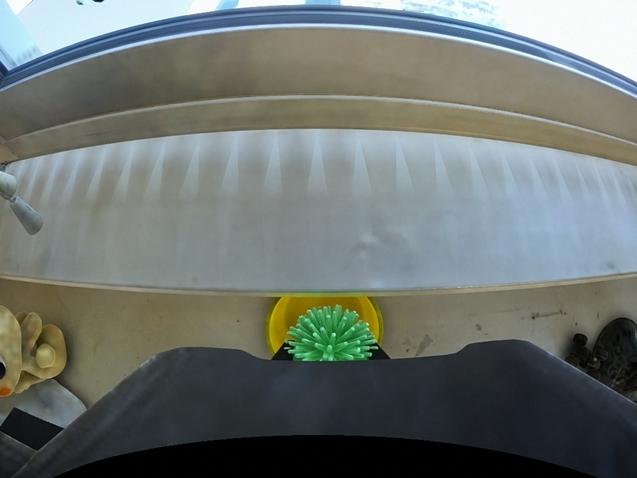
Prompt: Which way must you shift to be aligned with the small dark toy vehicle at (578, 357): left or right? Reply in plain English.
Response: To center on the small dark toy vehicle at (578, 357), the arm must translate right.

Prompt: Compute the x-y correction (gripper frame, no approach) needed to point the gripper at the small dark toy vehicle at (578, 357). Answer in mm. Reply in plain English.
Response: The alignment correction needed for the small dark toy vehicle at (578, 357) in the end effector's frame is 188 millimetres to the right and 53 millimetres down.

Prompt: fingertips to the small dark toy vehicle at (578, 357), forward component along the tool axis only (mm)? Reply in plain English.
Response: The gripper's remaining advance to be level with the small dark toy vehicle at (578, 357) is 22 millimetres.

